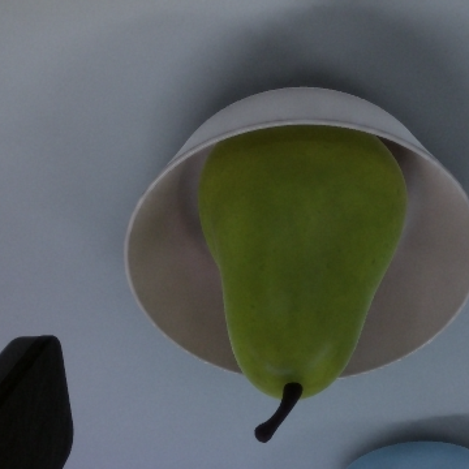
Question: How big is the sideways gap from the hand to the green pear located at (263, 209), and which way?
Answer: 0.6 inches left

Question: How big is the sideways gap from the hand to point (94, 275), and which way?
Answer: 3.7 inches left

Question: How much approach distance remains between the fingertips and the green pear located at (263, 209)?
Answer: ~2.6 inches

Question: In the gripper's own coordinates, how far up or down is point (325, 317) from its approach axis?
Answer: 0.9 inches down

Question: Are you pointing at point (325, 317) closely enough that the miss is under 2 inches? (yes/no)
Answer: yes

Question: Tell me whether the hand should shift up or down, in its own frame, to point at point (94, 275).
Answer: down

